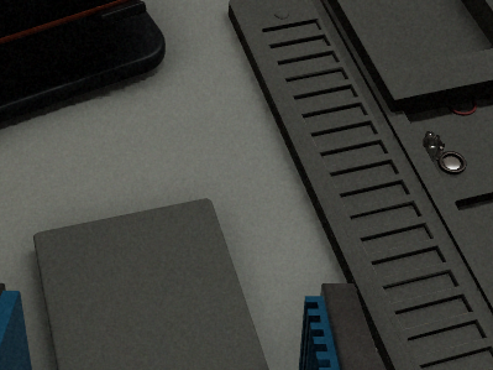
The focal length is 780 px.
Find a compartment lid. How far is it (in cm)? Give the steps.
Position in the image: (151, 271)
Edge pixels: (53, 344), (246, 305)
Size in the image = √((246 - 53)² + (344 - 305)²) = 197 px
Physical size ≈ 4.0 cm
Distance = focal length · physical size / size in the image = 780 · 4.0 / 197 = 15.8 cm
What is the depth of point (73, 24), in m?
0.21
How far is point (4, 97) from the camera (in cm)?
19.3
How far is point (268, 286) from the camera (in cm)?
17.2
